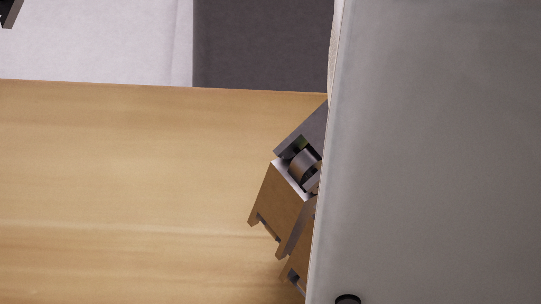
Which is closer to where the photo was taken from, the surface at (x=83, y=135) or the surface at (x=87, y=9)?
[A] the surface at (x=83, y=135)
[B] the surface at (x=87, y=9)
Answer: A
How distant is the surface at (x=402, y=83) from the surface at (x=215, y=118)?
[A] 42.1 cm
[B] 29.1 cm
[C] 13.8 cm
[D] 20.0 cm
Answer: A
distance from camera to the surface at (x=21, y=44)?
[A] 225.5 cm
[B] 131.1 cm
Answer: B
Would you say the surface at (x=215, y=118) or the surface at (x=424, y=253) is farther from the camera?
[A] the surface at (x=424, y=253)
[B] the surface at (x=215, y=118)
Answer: B
